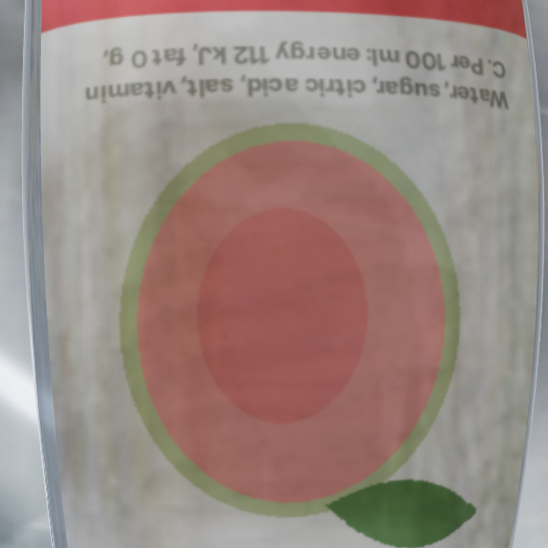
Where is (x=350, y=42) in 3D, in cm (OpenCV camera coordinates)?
(0.7, -2.0, 5.1)

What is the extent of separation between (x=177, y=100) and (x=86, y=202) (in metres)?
0.011

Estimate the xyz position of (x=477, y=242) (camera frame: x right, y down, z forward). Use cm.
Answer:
(1.8, -0.3, 5.3)

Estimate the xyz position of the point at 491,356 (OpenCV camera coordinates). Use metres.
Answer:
(0.020, 0.007, 0.054)

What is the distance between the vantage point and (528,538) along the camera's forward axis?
11.5cm

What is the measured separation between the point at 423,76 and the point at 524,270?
2.0 centimetres

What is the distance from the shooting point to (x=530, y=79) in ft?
0.181

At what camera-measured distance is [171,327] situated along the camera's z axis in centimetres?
5.1

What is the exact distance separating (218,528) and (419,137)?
38 mm

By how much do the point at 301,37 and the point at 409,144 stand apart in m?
0.013

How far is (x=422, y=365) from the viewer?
0.053 metres

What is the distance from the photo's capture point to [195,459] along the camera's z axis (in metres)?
0.052

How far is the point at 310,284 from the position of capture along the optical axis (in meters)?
0.052

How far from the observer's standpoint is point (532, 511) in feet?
0.377

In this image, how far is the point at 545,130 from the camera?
0.362ft

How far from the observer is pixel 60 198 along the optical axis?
5.1 cm
